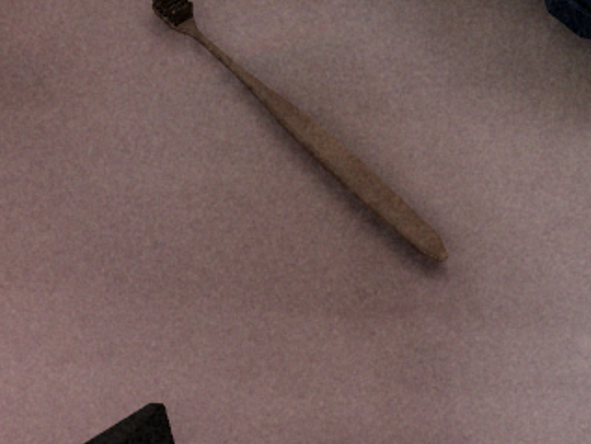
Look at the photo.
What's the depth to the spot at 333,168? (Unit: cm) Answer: 20.6 centimetres.
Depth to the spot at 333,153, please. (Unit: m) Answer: 0.208 metres.
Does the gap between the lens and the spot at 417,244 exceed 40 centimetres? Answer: No.
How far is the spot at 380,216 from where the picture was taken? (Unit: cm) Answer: 19.9 centimetres.
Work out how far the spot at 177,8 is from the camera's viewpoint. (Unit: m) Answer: 0.240 metres.
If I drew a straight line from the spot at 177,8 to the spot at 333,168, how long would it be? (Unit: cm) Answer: 10.4 centimetres.
